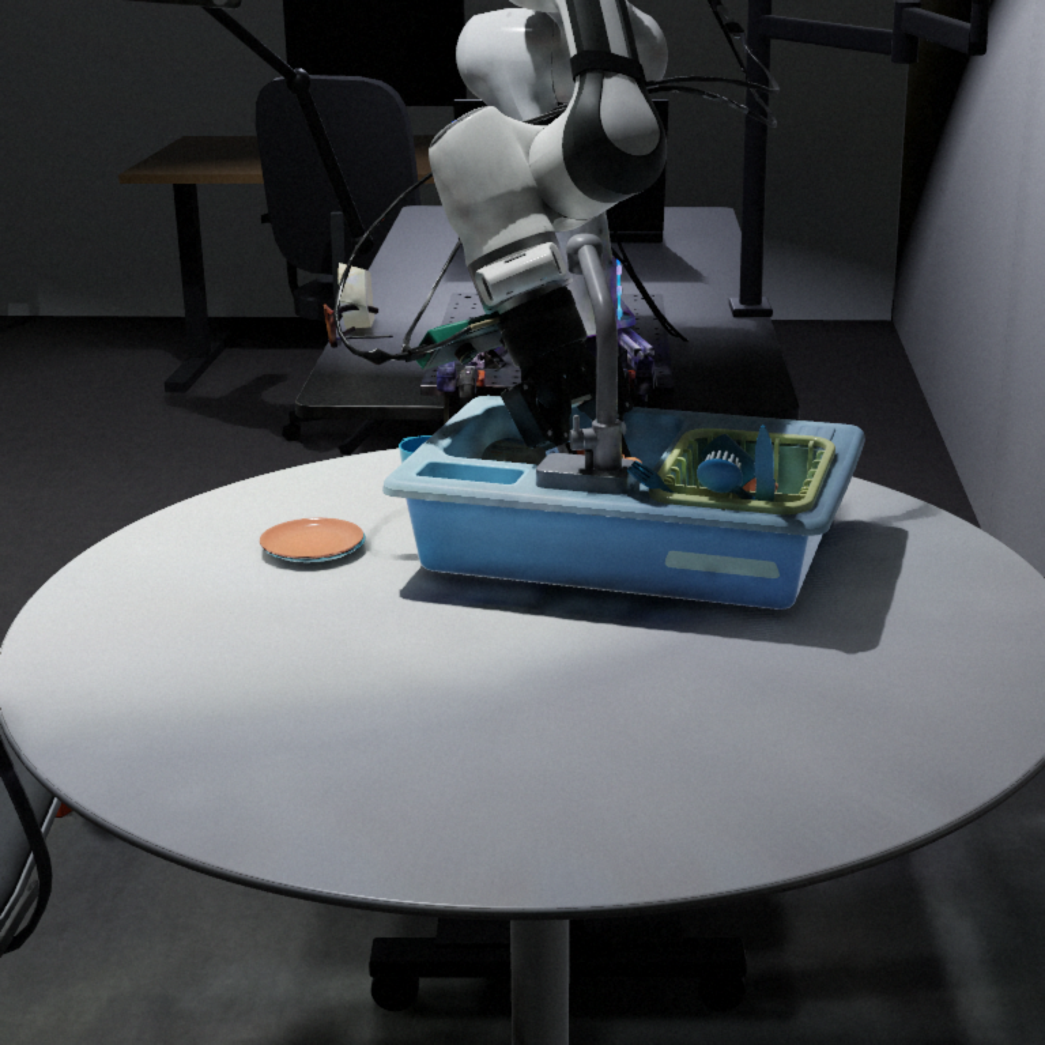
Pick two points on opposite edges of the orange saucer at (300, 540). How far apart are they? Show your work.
Physical size ≈ 9.7 cm
Edges: (260, 543), (362, 533)
Size in pixels = √((362 − 260)² + (543 − 533)²) = 102 px
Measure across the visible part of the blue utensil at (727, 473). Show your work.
Physical size ≈ 3.3 cm
Edges: (723, 492), (733, 454)
Size in pixels = √((733 − 723)² + (492 − 454)²) = 39 px
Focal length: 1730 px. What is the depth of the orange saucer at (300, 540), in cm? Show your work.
Depth = focal length × physical size ÷ size in pixels = 1730 × 9.7 ÷ 102 = 164.5 cm
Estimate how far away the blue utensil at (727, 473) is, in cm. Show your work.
Depth = focal length × physical size ÷ size in pixels = 1730 × 3.3 ÷ 39 = 146.4 cm
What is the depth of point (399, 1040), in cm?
262.1
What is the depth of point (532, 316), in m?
1.575
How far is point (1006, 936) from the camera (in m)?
2.838
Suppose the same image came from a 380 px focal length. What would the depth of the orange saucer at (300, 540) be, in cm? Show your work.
Depth = focal length × physical size ÷ size in pixels = 380 × 9.7 ÷ 102 = 36.1 cm
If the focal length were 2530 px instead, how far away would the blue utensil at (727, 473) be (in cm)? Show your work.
Depth = focal length × physical size ÷ size in pixels = 2530 × 3.3 ÷ 39 = 214.1 cm
